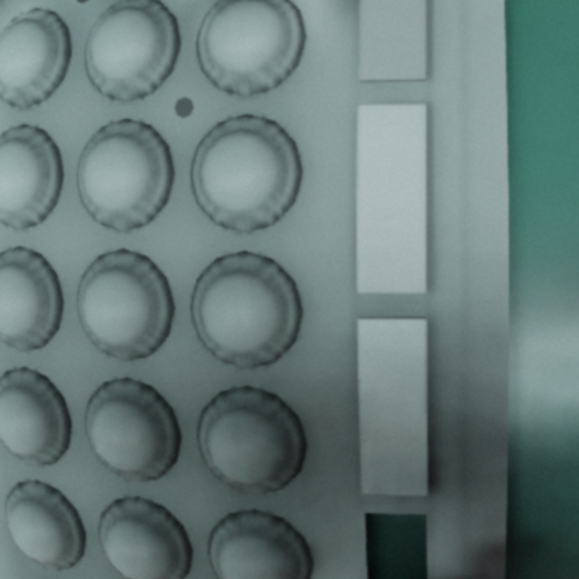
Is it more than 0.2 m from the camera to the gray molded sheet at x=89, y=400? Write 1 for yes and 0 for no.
0
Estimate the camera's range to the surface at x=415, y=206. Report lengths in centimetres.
10.7 cm or so.
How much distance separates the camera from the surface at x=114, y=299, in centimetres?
It's about 11.6 cm away.
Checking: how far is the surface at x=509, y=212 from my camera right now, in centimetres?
Roughly 10.7 cm.
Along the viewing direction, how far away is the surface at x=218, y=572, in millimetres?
The camera is 122 mm from the surface at x=218, y=572.
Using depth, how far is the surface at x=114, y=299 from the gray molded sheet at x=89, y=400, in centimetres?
It comes to 2.3 cm.
